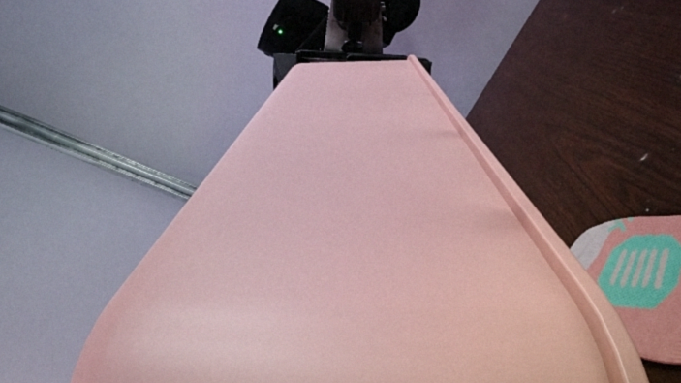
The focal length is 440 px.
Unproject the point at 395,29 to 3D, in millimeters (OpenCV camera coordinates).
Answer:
(54, -158, 427)

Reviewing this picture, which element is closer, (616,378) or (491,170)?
(616,378)

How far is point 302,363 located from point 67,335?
0.605 meters

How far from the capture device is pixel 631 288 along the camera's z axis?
303mm

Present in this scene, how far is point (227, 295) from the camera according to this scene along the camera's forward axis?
7.5cm

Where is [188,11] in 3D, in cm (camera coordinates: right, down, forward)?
(-25.7, -30.4, 74.3)

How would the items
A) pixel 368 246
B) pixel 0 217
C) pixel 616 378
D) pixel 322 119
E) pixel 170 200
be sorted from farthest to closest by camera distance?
pixel 170 200, pixel 0 217, pixel 322 119, pixel 368 246, pixel 616 378

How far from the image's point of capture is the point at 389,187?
4.42 inches

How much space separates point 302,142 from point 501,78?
0.603m

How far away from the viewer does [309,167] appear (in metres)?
0.126

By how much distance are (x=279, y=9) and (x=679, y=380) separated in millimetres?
425

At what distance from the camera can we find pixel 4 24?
0.762 metres

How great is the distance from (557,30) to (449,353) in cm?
61.1

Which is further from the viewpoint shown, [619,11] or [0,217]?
[0,217]

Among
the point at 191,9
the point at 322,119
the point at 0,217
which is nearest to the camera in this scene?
the point at 322,119

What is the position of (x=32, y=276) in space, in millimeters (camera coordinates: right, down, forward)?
(-411, 114, 593)

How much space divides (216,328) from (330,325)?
0.018 meters

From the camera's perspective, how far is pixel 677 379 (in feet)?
0.851

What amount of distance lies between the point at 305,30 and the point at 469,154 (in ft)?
1.126

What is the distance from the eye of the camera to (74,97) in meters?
0.817

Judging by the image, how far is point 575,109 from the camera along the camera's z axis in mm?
460

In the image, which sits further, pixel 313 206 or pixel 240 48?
pixel 240 48

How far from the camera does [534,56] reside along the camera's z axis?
596mm
